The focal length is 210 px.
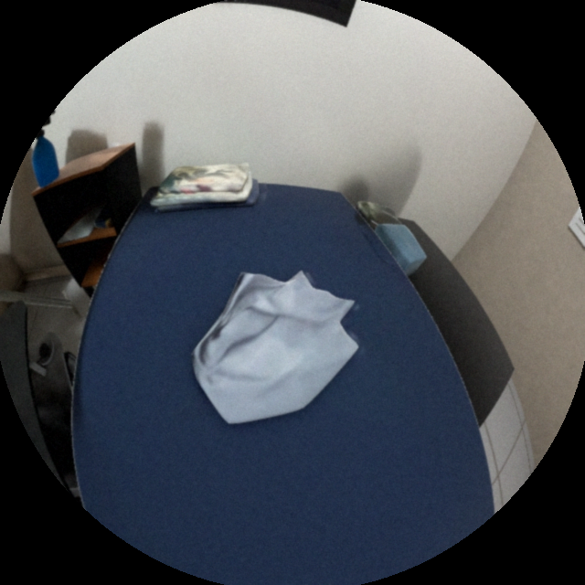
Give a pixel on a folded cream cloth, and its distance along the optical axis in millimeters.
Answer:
(236,196), 478 millimeters

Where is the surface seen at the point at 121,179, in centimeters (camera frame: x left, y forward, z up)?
(49.7, 38.9, 32.7)

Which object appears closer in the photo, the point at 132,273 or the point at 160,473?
the point at 160,473

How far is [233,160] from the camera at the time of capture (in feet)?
1.960

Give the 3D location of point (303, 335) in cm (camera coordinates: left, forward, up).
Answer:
(-1.5, 27.6, -5.8)

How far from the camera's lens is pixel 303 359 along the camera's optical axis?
0.809 feet

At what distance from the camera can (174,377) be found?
9.17 inches

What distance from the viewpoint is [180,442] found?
7.18 inches

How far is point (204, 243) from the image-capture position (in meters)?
0.403

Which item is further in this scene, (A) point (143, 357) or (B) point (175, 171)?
(B) point (175, 171)

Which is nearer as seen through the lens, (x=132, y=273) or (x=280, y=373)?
(x=280, y=373)

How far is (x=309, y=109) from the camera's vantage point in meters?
0.495

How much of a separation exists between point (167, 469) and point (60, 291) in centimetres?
118.5

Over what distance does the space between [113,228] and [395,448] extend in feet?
2.731

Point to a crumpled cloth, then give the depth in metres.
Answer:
(267, 365), 0.243 metres

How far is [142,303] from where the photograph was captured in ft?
0.936

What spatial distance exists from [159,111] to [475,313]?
1353 mm

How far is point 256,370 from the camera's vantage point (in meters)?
0.235

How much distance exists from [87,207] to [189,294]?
0.731m
